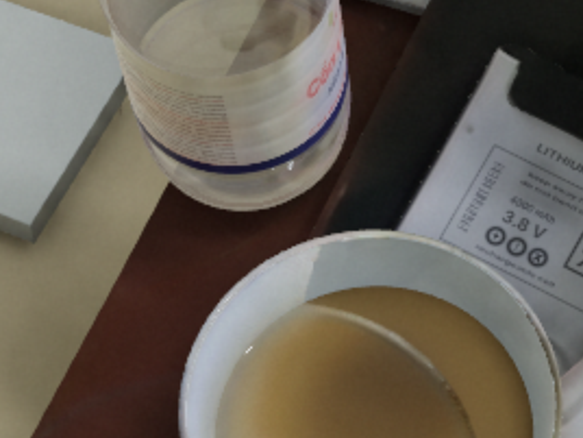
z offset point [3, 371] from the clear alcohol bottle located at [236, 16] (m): 0.245
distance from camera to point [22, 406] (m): 1.082
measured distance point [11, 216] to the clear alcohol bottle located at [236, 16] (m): 0.268
